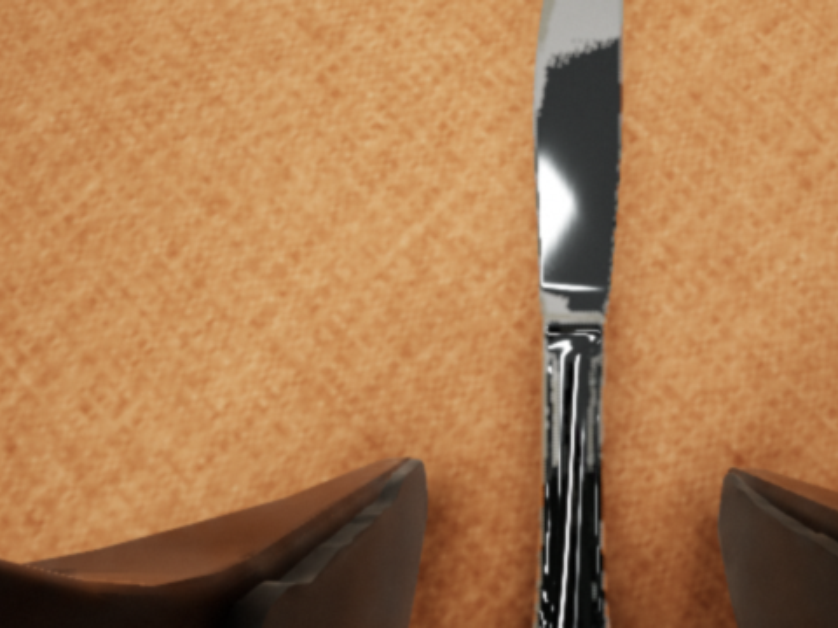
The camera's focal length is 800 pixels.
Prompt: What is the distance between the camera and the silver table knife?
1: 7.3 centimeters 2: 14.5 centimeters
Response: 2

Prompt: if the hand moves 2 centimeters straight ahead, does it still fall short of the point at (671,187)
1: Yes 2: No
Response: 1

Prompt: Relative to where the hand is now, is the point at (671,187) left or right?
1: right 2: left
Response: 1

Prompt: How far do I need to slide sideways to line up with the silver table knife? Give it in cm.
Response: left 0.1 centimeters

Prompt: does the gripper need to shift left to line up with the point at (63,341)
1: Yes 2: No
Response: 1

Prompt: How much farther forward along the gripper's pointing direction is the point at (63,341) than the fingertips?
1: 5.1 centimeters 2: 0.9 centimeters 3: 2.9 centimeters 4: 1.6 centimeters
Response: 3

